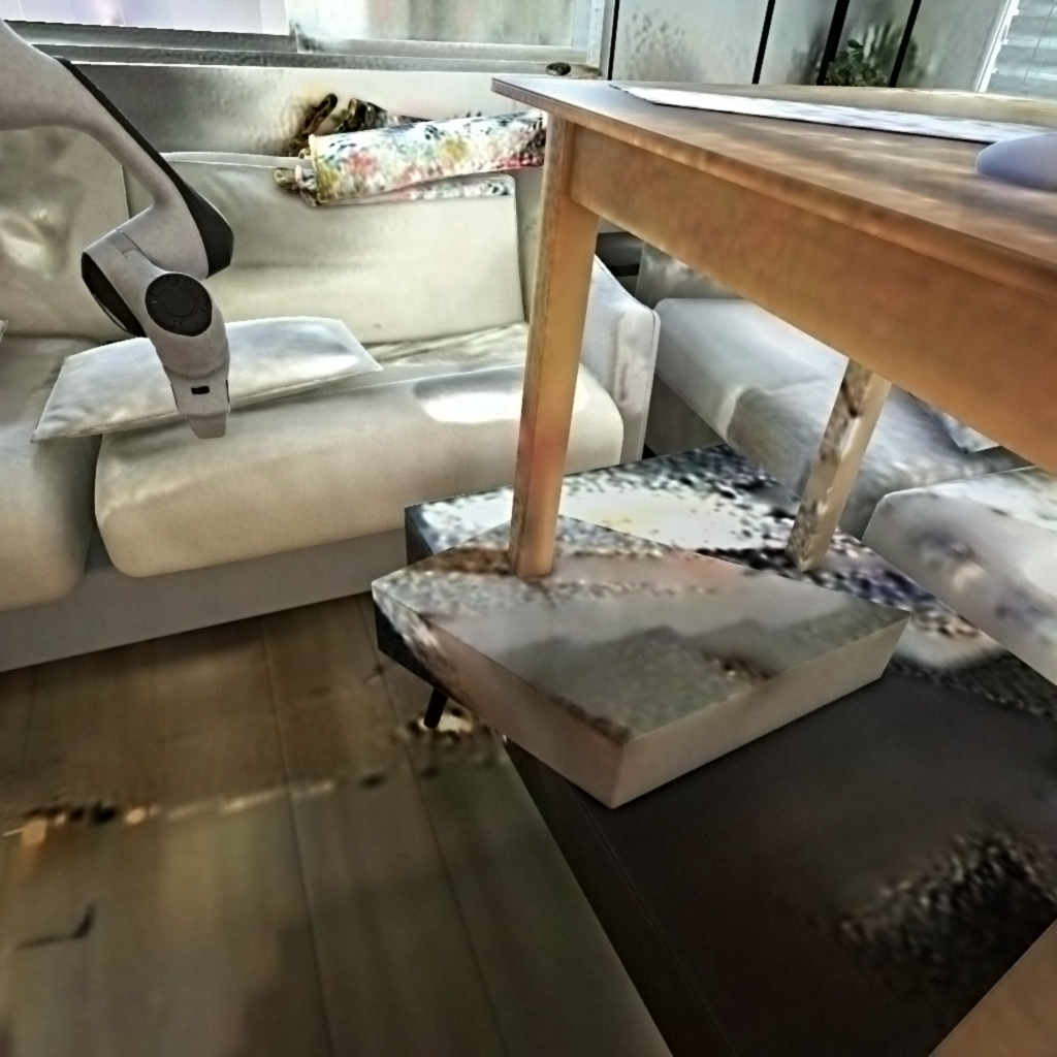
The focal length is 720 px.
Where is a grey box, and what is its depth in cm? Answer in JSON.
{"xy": [687, 641], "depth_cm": 68.8}
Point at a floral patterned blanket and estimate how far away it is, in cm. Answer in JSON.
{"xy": [408, 149], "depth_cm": 157.4}
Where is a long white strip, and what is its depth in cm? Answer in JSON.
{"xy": [839, 116], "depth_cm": 42.7}
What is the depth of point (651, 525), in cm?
99.7
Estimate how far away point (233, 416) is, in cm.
117.4
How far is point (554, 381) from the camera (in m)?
0.617
